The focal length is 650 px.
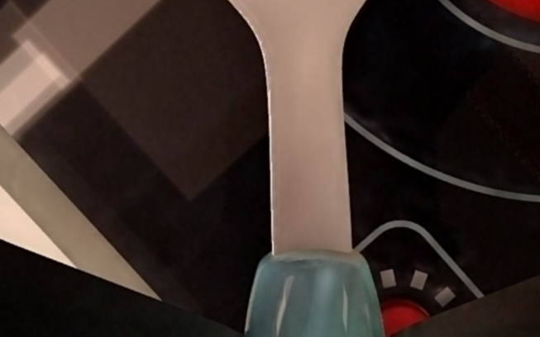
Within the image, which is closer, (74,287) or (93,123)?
(74,287)

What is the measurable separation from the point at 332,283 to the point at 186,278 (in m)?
0.042

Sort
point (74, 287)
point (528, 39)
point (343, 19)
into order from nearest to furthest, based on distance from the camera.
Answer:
point (74, 287)
point (343, 19)
point (528, 39)

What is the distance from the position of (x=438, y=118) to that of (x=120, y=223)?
0.179ft

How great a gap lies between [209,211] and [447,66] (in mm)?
45

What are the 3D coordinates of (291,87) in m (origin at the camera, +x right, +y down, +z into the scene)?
(0.003, -0.009, 0.075)

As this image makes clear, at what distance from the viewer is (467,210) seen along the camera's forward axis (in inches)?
4.09

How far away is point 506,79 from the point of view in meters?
0.100

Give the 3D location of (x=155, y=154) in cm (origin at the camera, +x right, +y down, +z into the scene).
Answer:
(-1.8, -0.2, 10.7)

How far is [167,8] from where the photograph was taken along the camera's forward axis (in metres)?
0.104

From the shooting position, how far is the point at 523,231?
0.340ft

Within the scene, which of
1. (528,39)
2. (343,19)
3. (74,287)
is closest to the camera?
(74,287)

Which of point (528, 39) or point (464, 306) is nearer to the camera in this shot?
point (464, 306)

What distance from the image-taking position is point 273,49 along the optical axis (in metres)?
0.075

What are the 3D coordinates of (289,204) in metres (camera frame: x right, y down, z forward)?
(0.002, 0.004, 0.076)

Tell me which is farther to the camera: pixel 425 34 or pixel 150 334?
pixel 425 34

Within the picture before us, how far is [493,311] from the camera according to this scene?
0.036m

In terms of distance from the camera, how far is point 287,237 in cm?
7.6

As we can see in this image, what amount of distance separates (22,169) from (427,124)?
0.216 ft

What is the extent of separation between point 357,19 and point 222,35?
0.071ft

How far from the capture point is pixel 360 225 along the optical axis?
106 mm

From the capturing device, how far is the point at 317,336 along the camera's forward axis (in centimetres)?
7.4

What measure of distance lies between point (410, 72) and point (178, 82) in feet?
0.122
